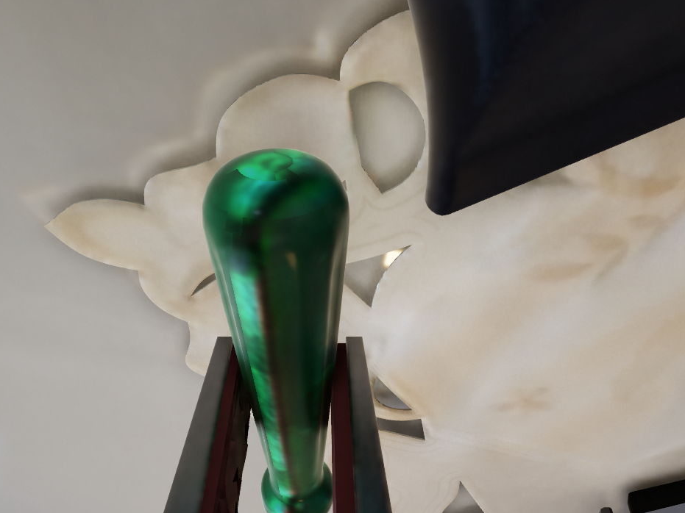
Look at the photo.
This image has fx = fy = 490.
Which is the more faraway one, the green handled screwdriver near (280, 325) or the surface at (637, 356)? surface at (637, 356)
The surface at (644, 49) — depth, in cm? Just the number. 6.9
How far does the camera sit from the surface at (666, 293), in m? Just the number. 0.168
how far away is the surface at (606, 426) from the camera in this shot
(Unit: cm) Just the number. 21.3
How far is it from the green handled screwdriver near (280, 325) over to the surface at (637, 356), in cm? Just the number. 16.3
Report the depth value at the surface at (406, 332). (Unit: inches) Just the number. 6.8
